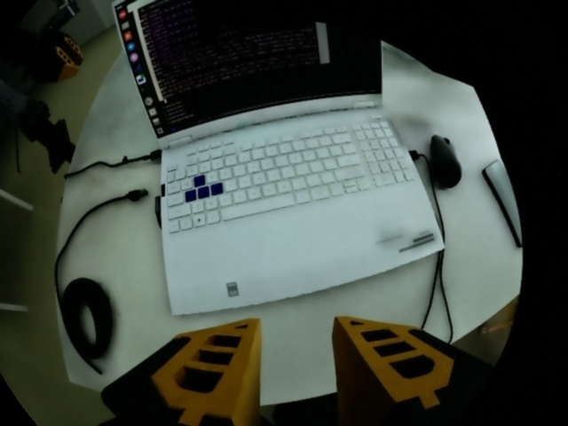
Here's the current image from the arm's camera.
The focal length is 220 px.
**Question:** I'd like to know which is nearer the camera: the spot at pixel 214,371 or the coiled black cable @ 97,307.
[a] the coiled black cable @ 97,307 [b] the spot at pixel 214,371
**Answer:** [b] the spot at pixel 214,371

**Question:** what depth is the computer mouse @ 450,171 at
[a] 26 cm [b] 39 cm
**Answer:** [a] 26 cm

**Question:** Of the spot at pixel 168,55 and the spot at pixel 91,282, is the latter farther from the camera?
[a] No [b] Yes
**Answer:** [b] Yes

